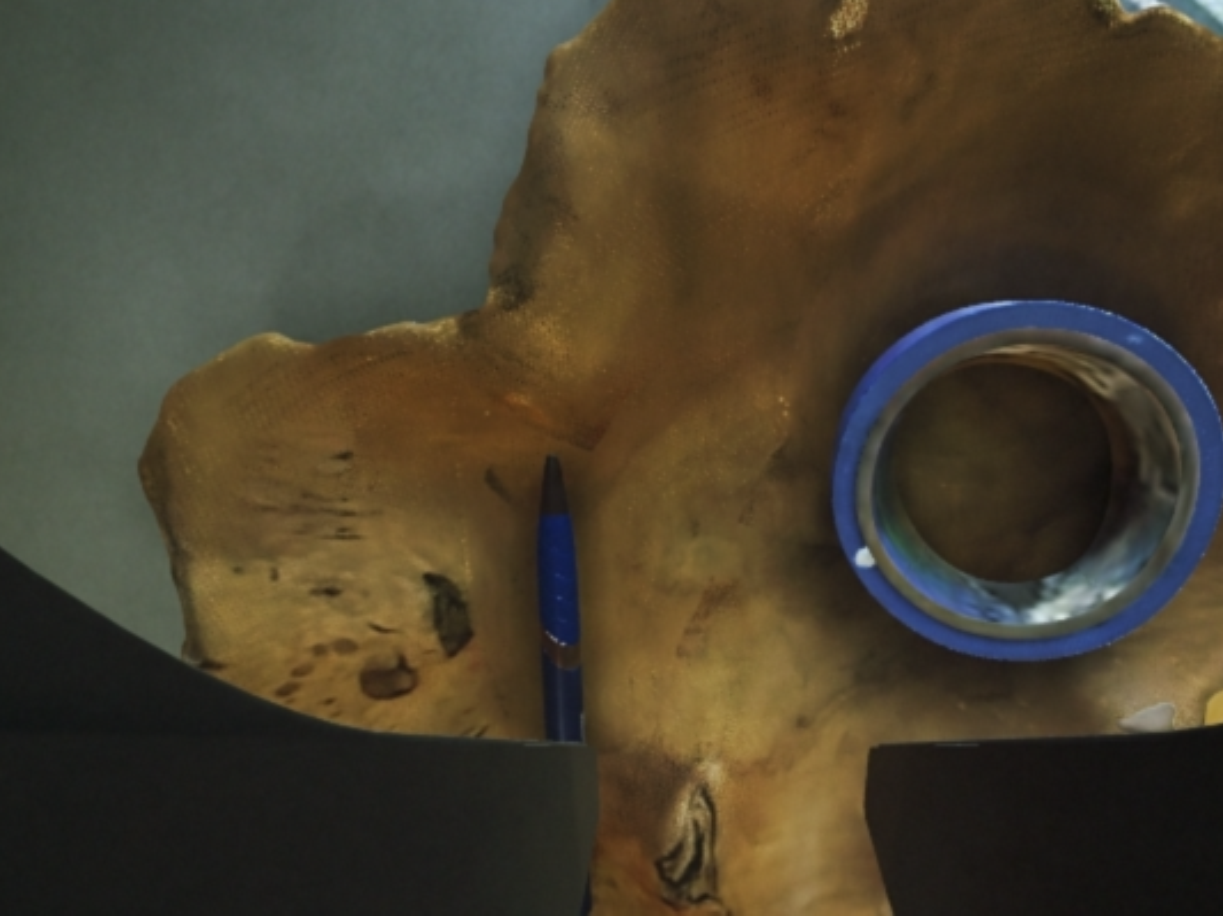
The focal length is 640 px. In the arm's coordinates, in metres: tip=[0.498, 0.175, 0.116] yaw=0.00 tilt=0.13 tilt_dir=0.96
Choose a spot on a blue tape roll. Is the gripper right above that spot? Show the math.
Blue tape roll: pixel (1153, 391)
Where the gripper would land: (692, 535)
Gap right in the picture ~ 0.109 m
Gap up in the picture ~ 0.048 m
Picture right, in the arm's axes = (cos(yaw), sin(yaw)) = (cos(0.00), sin(0.00)) = (1.000, 0.000)
Picture up, in the arm's axes = (-sin(yaw), cos(yaw)) = (0.000, 1.000)
Move = gap right * picture right + gap up * picture up = 0.109 * (1.000, 0.000) + 0.048 * (0.000, 1.000) = (0.109, 0.048) m
New position = tip + move = (0.498, 0.175) + (0.109, 0.048) = (0.607, 0.223) m
Distance to move = sqrt(0.109**2 + 0.048**2) = 0.119 m
Lined up (within 0.02 m)? 0.119 >= 0.02, so no
